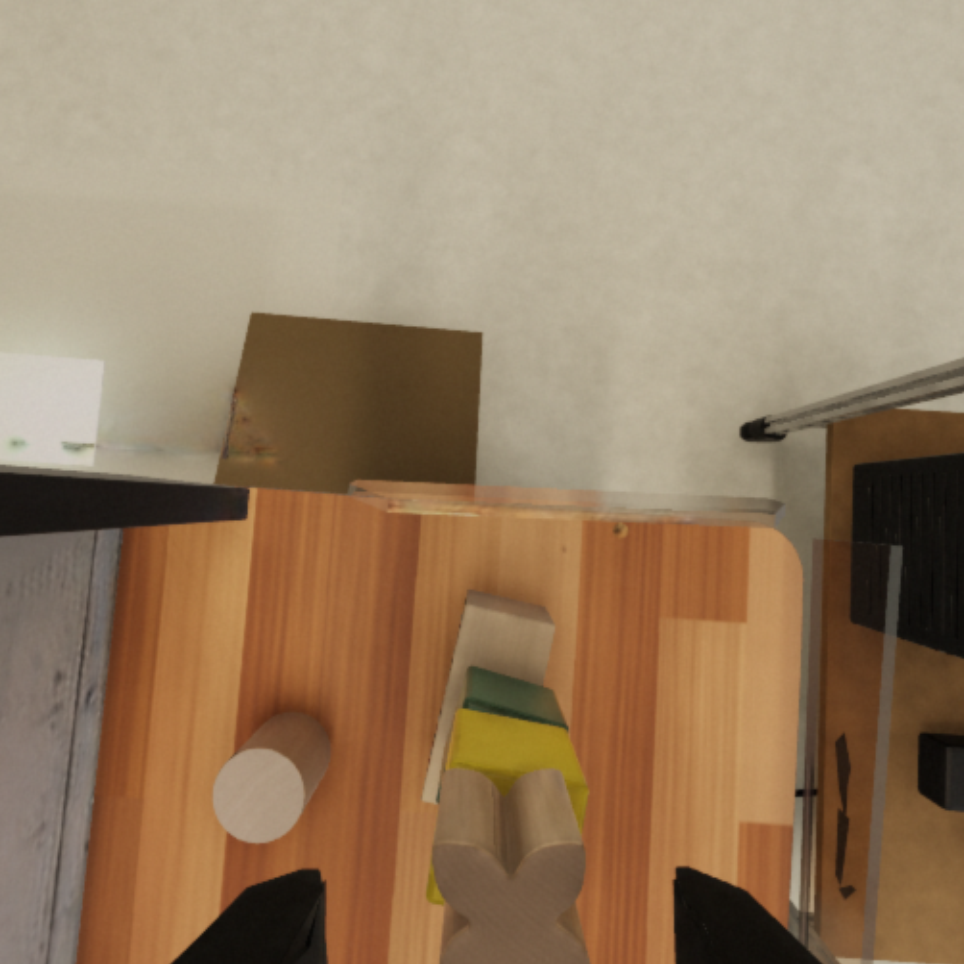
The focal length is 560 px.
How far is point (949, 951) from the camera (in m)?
0.54
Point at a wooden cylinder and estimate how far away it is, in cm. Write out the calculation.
Pixel: (271, 759)
Edges: (242, 746), (304, 808)
Size in the image = √((304 − 242)² + (808 − 746)²) = 88 px
True size ≈ 2.7 cm
Distance = focal length × true size / size in the image = 560 × 2.7 / 88 = 17.2 cm
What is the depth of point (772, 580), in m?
0.20
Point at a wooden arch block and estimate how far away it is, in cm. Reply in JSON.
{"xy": [507, 628], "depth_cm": 17.3}
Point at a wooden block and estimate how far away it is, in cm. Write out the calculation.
Pixel: (511, 847)
Edges: (437, 889), (583, 883)
Size in the image = √((583 − 437)² + (889 − 883)²) = 146 px
True size ≈ 2.3 cm
Distance = focal length × true size / size in the image = 560 × 2.3 / 146 = 8.8 cm
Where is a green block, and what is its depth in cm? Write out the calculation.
Pixel: (504, 690)
Edges: (461, 688), (560, 705)
Size in the image = √((560 − 461)² + (705 − 688)²) = 100 px
True size ≈ 2.9 cm
Distance = focal length × true size / size in the image = 560 × 2.9 / 100 = 16.2 cm
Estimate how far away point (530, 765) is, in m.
0.12
